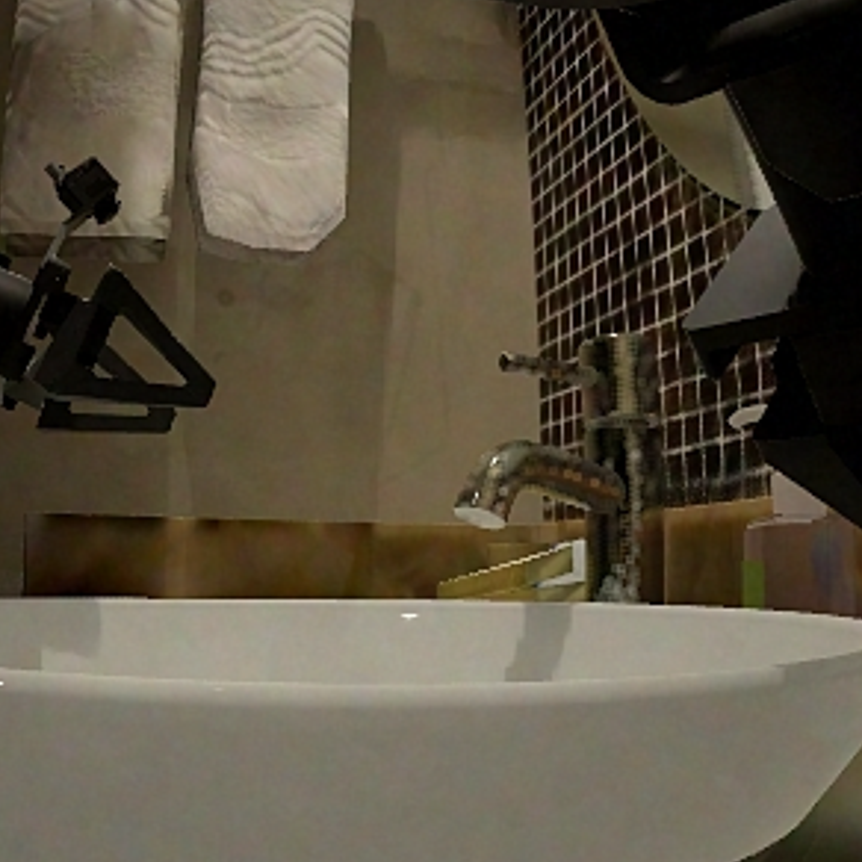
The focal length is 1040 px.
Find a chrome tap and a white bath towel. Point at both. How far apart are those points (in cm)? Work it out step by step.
Chrome tap: at (633, 376), depth ~ 55.6 cm
White bath towel: at (255, 137), depth ~ 73.1 cm
Difference in the image plane ~ 28.5 cm
Depth difference = 73.1 - 55.6 = 17.5 cm
Total distance = sqrt(difference in the image plane**2 + depth difference**2) = sqrt(28.5**2 + 17.5**2) = 33.4 cm
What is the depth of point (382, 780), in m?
0.16
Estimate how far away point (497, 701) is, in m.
0.16
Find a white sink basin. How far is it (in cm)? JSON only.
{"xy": [202, 739], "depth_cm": 15.7}
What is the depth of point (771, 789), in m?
0.20
